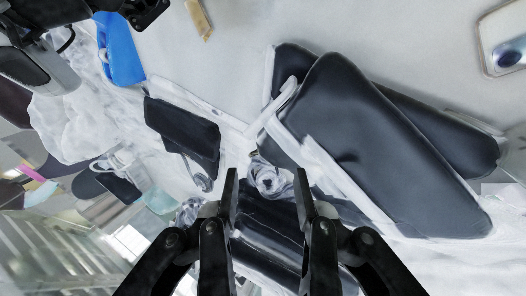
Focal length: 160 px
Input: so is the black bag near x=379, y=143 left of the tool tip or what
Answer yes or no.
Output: No.
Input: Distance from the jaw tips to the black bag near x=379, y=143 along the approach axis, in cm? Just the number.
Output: 9.7
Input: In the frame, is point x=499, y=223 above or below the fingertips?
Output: Below.
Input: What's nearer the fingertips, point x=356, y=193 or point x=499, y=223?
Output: point x=356, y=193
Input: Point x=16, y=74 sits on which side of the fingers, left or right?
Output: left
